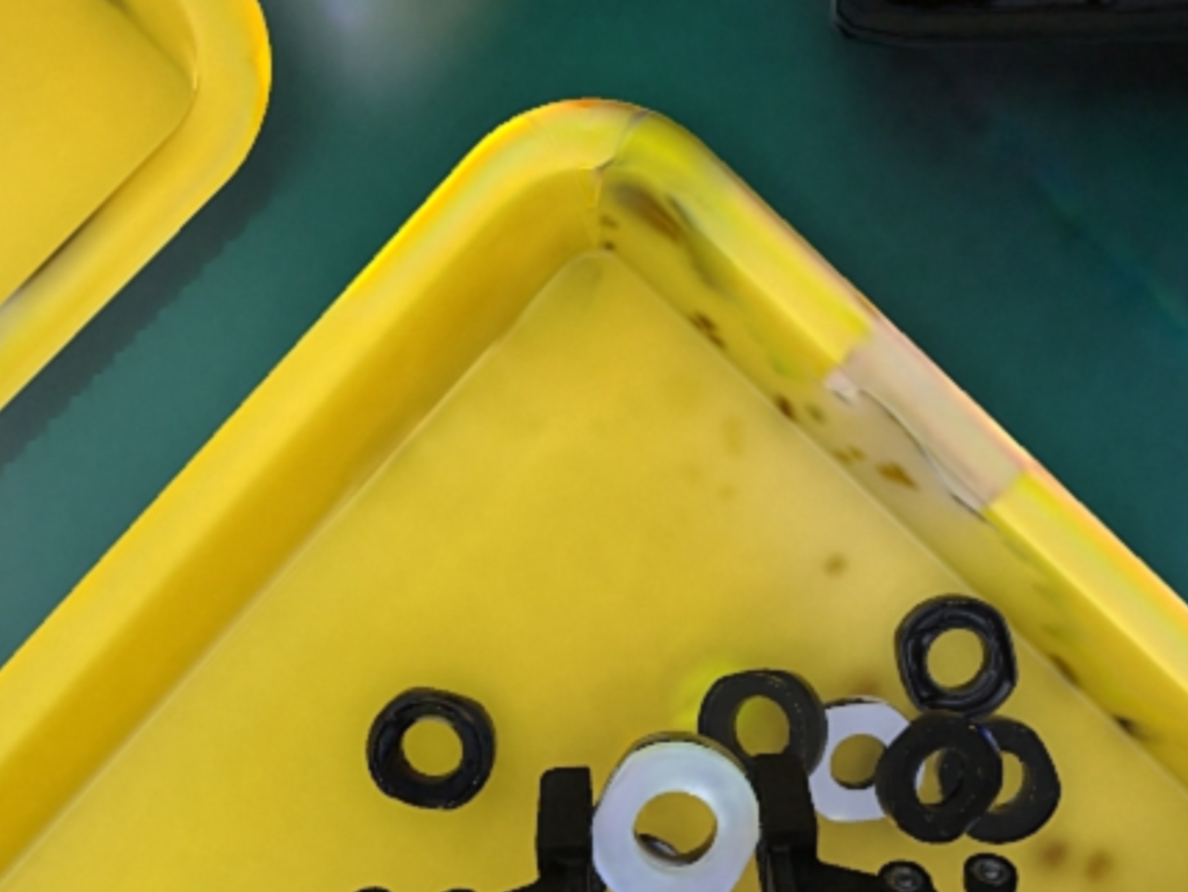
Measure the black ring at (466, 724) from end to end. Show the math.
Actual span: about 2.7 cm
Edge pixels: (368, 733), (493, 764)
Apparent span = sqrt((493 - 368)^2 + (764 - 733)^2) = 129 px
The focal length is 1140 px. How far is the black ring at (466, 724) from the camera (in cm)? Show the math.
Depth = focal length * actual span / apparent span = 1140 * 2.7 / 129 = 23.9 cm
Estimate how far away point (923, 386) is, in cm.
21.9
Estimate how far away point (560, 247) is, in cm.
23.7
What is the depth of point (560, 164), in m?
0.215
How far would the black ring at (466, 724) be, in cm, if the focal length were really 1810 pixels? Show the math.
Depth = focal length * actual span / apparent span = 1810 * 2.7 / 129 = 37.9 cm
